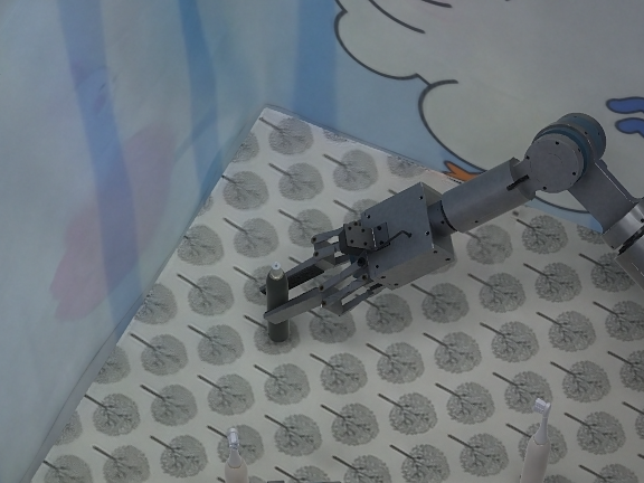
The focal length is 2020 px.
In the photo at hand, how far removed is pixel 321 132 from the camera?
7.872 ft

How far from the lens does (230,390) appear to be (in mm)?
2225

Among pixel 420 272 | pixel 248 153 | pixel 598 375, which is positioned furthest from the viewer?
pixel 248 153

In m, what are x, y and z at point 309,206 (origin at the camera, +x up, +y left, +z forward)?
(0.041, 0.015, 2.347)

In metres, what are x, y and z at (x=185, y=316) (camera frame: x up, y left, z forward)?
(-0.085, 0.154, 2.273)

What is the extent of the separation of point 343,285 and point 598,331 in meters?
0.29

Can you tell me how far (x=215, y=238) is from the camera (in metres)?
2.33

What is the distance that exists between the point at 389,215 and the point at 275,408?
0.27 metres

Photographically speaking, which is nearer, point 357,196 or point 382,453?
point 382,453

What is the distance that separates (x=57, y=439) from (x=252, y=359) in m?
0.23

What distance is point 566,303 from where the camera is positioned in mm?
2281

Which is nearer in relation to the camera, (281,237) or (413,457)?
(413,457)

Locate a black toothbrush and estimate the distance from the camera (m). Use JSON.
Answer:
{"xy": [280, 282], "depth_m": 2.136}

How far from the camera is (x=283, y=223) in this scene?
233.5 centimetres

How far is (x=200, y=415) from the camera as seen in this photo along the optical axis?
221.0 centimetres

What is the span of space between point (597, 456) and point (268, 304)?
15.39 inches

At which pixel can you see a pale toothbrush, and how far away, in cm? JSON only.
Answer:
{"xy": [536, 475], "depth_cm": 209.7}

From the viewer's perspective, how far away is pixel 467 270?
7.556 feet

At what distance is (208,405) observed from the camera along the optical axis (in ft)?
7.27
